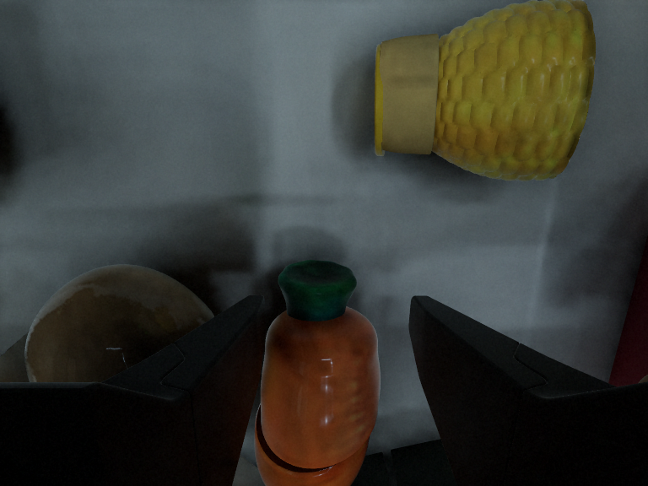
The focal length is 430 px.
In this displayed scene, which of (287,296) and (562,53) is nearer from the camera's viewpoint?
(562,53)

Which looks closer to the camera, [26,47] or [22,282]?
[26,47]

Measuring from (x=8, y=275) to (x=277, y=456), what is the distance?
95 mm

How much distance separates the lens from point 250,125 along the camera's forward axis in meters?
0.12

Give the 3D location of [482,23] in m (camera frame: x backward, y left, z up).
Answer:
(-0.086, -0.032, 0.044)

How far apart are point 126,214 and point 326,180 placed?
2.26 inches

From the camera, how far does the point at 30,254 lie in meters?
0.12

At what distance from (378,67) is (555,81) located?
0.03 m

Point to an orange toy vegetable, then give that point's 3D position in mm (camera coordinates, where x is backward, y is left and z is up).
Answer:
(327, 386), at (-105, -1, -35)

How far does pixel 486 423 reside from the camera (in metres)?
0.07

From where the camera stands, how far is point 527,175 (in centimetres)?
9.4

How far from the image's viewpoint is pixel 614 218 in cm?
12.7

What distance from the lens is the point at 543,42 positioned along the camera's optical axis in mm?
79

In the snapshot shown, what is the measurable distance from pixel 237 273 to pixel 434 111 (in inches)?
2.89

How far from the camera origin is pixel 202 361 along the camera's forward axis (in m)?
0.07

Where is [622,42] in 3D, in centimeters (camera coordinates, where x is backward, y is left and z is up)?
(-11.1, -7.8, 5.2)

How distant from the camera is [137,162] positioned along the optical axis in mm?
117

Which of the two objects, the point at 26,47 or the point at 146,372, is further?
the point at 26,47
